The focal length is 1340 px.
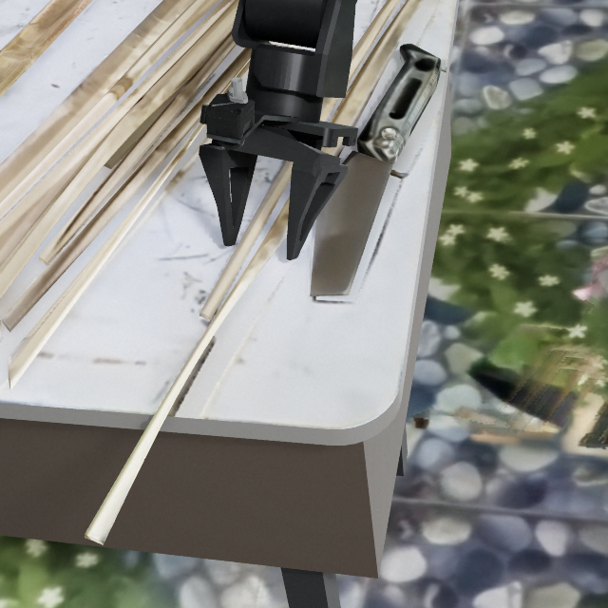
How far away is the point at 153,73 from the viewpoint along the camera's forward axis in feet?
3.781

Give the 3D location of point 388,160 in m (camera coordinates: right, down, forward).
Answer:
(0.066, -0.113, 1.045)

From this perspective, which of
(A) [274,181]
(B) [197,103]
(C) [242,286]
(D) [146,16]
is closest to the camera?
(C) [242,286]

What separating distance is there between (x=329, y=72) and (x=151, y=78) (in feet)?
0.855

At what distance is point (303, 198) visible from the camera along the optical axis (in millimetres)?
947

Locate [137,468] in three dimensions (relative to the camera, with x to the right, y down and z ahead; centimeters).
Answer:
(-10.9, 10.7, 87.0)

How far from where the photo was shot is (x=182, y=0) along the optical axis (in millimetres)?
1222

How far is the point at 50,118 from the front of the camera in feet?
3.672

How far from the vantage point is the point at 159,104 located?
1.112 meters

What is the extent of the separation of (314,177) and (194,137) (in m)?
0.178

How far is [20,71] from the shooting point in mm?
1169

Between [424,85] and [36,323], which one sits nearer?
[36,323]

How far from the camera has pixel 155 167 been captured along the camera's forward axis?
1071 millimetres

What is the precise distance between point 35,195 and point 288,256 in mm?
225

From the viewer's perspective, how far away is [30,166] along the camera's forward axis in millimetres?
1086

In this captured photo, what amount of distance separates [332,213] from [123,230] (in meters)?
0.159
